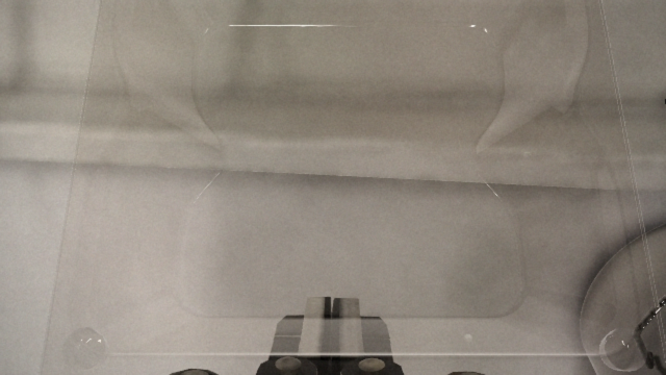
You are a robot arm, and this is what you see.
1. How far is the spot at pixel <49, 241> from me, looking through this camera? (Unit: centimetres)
25.1
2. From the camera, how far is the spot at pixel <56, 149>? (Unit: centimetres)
19.7
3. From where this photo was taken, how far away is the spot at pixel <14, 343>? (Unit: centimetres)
27.5
